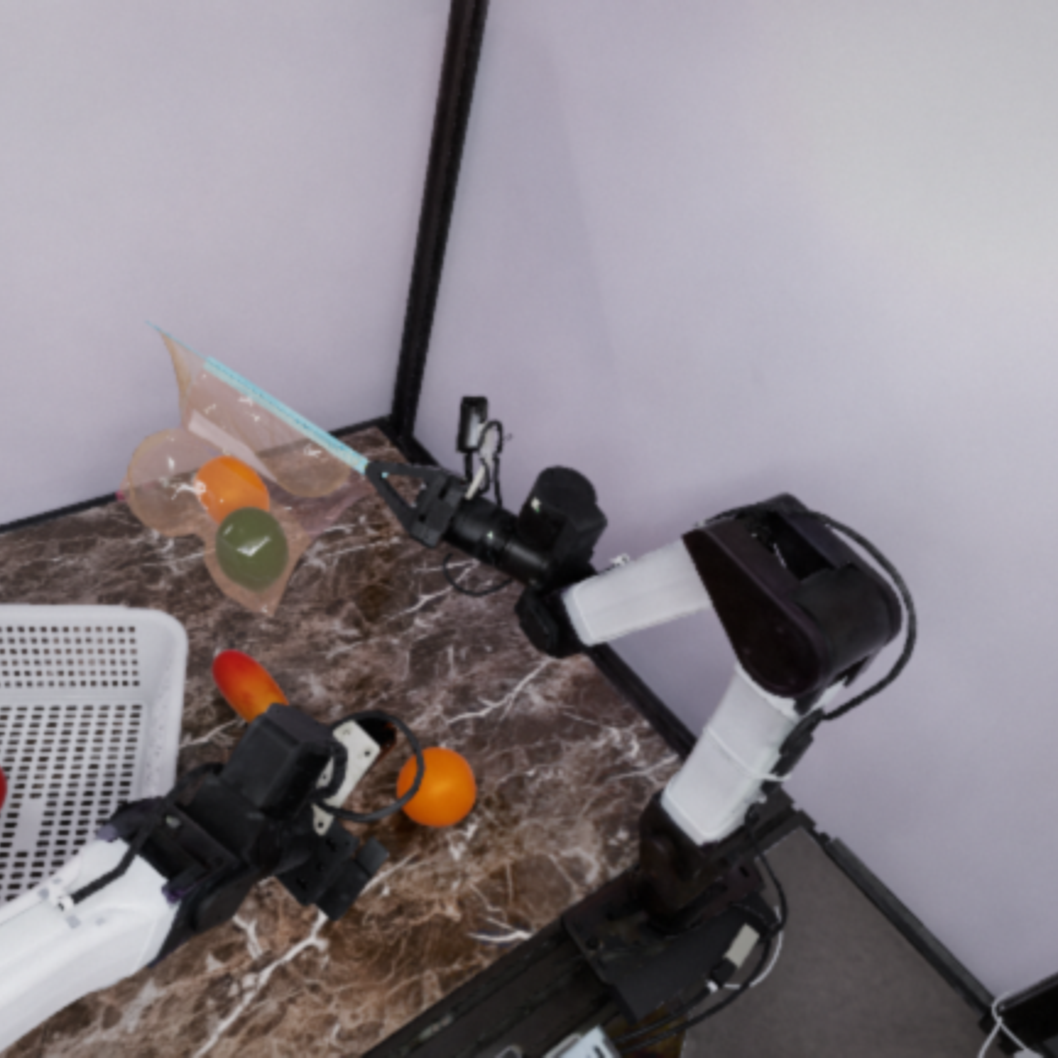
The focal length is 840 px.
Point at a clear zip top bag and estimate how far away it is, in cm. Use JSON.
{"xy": [162, 493], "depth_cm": 76.3}
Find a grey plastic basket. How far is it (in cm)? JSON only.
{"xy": [160, 711], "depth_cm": 81.3}
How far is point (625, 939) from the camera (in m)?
0.760
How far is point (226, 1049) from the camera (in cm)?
67.7
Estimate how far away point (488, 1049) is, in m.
0.704
